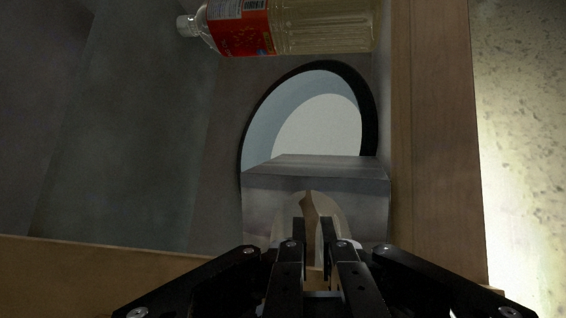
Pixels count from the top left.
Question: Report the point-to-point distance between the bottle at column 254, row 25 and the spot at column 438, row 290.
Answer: It's about 14.8in.

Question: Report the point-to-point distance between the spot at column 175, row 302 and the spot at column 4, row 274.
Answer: It's about 10.2in.

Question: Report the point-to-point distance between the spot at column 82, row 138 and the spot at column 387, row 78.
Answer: It's about 13.3in.

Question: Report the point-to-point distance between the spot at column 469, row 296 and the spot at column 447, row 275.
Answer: It's about 0.5in.

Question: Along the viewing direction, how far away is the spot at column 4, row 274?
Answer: Maybe 9.7in.

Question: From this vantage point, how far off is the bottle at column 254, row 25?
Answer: About 14.9in from the camera.

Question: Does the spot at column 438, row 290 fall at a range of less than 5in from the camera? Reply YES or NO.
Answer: YES

